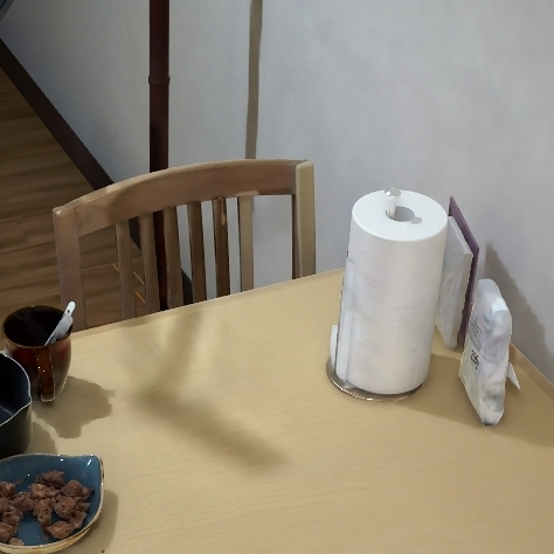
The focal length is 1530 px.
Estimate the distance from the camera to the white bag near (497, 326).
2.19 meters

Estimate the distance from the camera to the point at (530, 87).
2.24 meters

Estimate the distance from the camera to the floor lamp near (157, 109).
3.02 meters

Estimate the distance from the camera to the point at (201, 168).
2.63 meters

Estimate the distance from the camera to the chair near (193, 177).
2.62 meters

